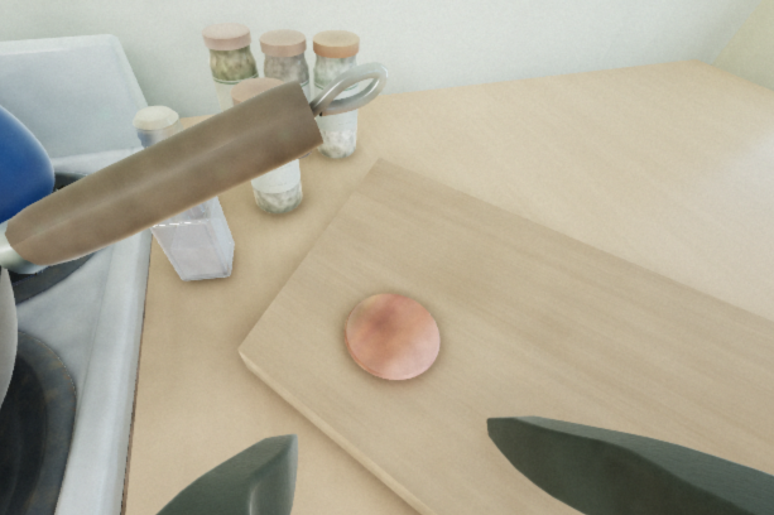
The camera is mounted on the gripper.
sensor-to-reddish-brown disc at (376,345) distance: 20.6 centimeters
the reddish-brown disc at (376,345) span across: 6.0 centimeters
